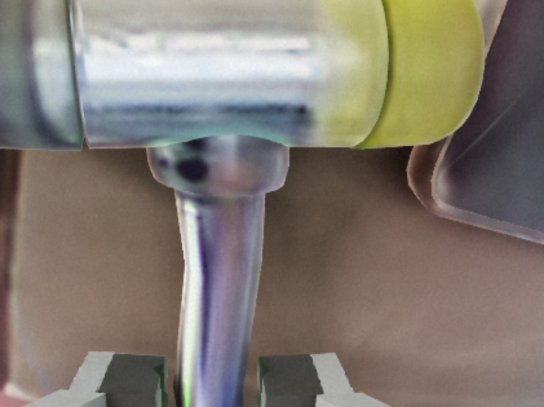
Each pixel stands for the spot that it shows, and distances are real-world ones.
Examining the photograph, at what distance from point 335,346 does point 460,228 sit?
4.0 cm

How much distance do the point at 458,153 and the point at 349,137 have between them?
3.3cm

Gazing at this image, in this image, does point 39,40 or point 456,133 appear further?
point 456,133

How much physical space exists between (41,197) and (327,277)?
0.207 ft

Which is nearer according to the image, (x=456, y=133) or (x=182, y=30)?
(x=182, y=30)

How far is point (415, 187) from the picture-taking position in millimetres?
94

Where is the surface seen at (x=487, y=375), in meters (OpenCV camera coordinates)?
(0.060, 0.047, 0.127)

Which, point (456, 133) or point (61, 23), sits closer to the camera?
point (61, 23)

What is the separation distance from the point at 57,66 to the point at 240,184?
1.07 inches

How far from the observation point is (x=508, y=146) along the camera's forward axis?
8.8cm

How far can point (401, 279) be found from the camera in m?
0.11

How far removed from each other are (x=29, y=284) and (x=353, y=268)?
0.07m

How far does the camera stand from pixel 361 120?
0.198 feet

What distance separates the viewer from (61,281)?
104mm

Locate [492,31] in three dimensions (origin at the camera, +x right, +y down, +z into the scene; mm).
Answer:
(39, -29, 78)

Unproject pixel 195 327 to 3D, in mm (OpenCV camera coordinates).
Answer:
(-12, 20, 78)

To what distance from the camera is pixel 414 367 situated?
12.2cm

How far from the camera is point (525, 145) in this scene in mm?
88

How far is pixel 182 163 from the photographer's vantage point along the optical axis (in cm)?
6.5

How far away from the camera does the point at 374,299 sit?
0.371 feet

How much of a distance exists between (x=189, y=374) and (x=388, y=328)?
2.14 inches
